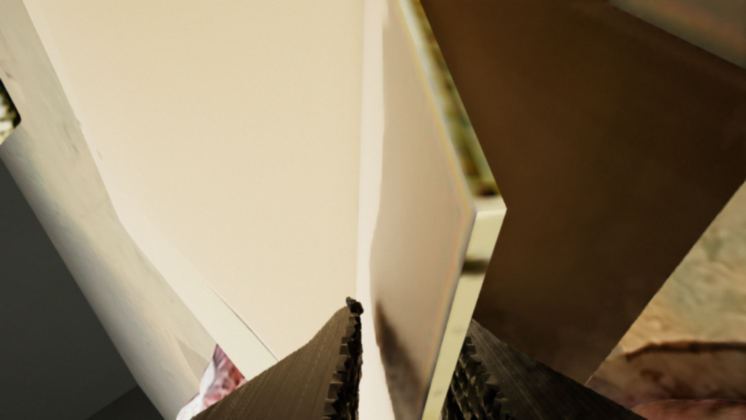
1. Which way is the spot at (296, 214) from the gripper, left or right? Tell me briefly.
Left, judging by the image.
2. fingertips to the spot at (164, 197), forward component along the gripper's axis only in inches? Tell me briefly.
6.8in ahead.
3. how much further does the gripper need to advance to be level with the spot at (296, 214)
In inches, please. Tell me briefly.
About 2.1in.
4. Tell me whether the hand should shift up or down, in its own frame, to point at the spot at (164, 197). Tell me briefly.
Move down.
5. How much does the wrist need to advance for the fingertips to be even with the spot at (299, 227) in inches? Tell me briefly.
Approx. 2.2in.
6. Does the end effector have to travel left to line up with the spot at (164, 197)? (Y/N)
Y.
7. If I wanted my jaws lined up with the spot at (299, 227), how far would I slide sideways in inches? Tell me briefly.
Close to 1.2in left.
